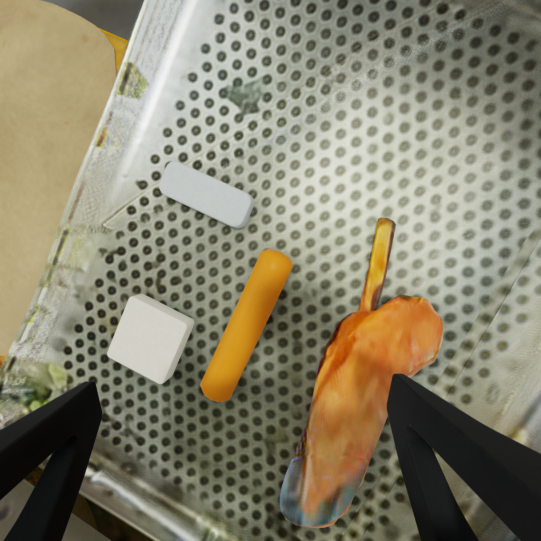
<question>In the actual world, pixel [269, 479] is how far from the perforated metal tray at [444, 389]?</question>
<answer>12.3 cm</answer>
<question>Measure the sausage at [250, 305] to the skewered chicken at [352, 368], straight line.</question>
<answer>6.6 cm</answer>
<question>depth of the light grey block at [210, 189]</question>
<answer>21.8 cm</answer>
